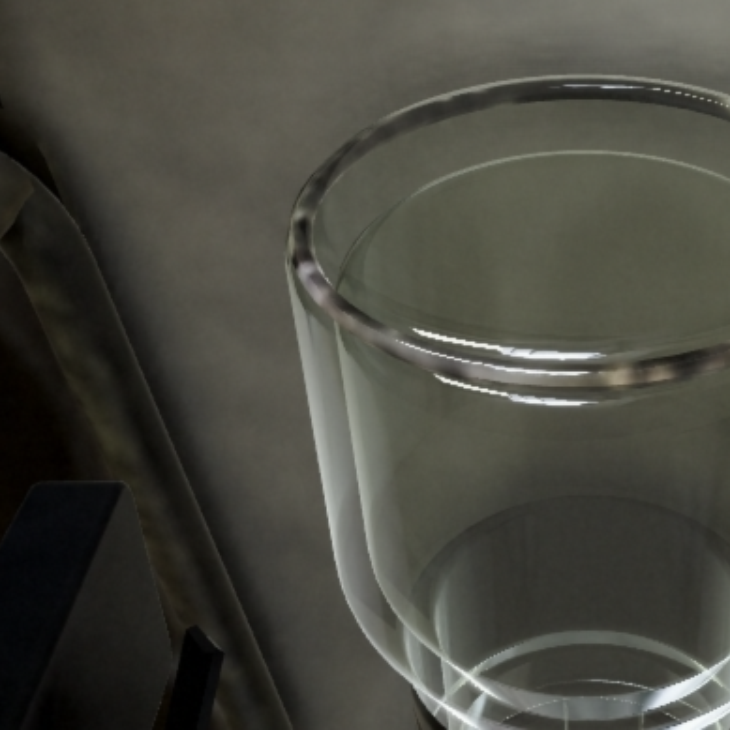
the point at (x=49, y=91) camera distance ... 14.1 centimetres
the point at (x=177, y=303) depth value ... 15.4 centimetres
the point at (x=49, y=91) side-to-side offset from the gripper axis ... 5.0 centimetres to the left
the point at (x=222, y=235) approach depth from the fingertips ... 4.0 centimetres
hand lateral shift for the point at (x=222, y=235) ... 3.4 centimetres to the left
